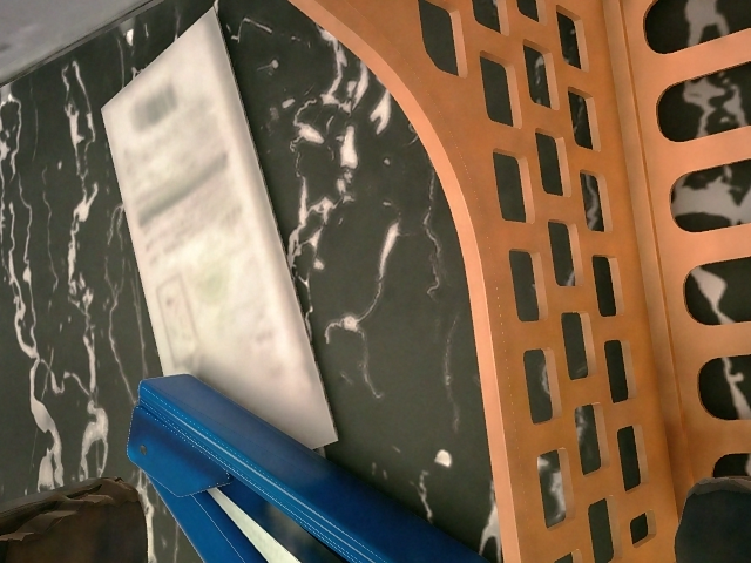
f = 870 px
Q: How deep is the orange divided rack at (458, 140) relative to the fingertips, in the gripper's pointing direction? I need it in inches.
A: 3.5
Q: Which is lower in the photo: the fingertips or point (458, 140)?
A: the fingertips
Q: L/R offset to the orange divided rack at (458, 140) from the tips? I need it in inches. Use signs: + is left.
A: -0.5
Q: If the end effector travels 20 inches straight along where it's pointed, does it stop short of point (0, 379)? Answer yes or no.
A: no
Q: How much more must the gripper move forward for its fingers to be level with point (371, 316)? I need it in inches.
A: 6.7
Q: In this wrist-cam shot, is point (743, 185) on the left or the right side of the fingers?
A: right
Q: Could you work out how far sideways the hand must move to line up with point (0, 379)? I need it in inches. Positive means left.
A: 7.8
